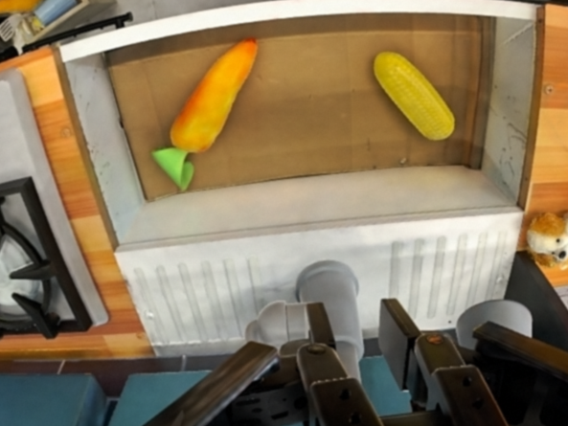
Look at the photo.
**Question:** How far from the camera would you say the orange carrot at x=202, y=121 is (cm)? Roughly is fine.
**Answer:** 32 cm

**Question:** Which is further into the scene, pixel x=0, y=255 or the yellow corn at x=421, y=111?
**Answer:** The yellow corn at x=421, y=111

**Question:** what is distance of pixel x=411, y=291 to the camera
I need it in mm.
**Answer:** 332 mm

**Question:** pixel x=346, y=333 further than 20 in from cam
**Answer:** No

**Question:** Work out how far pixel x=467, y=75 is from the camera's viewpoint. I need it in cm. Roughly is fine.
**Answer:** 34 cm

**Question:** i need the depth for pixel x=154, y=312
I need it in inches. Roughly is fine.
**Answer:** 13 in

